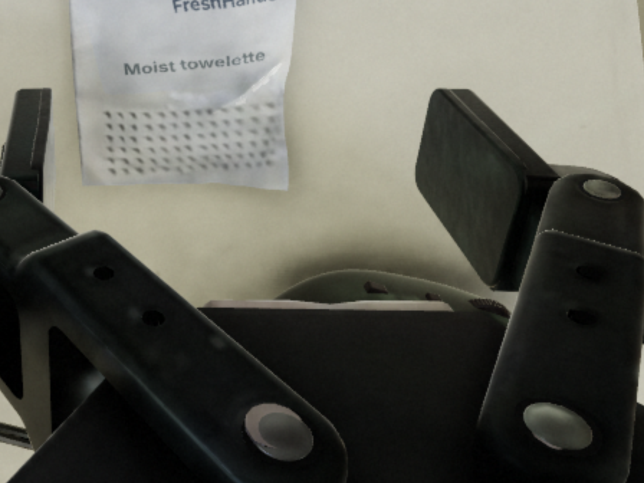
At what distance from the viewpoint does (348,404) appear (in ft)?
0.296

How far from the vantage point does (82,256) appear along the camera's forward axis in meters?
0.092

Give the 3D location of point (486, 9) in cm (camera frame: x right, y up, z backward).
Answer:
(4.2, 6.3, -23.5)

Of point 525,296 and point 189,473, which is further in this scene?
point 525,296

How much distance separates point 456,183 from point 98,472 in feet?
0.327

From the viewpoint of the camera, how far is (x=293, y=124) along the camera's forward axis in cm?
24.0

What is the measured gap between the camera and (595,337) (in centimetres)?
9.6

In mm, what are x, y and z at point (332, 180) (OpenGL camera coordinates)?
(2, 19, -254)

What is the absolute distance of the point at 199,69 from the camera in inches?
8.58

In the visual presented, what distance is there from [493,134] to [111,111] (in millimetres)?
113

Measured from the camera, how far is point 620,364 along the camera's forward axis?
9.3 cm

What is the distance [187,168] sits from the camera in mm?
238

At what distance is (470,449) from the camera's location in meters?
0.088

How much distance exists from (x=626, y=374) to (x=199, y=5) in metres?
0.149
